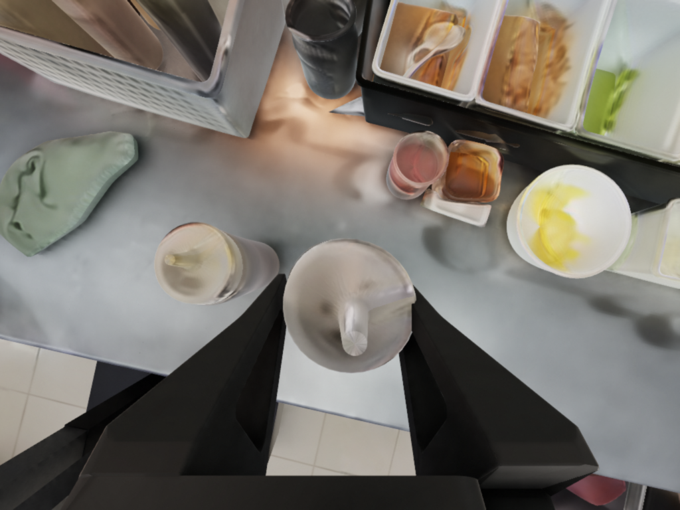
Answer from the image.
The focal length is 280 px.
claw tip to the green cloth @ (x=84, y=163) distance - 13.2 inches
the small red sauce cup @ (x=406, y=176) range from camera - 11.4 inches
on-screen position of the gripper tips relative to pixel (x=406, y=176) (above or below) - below
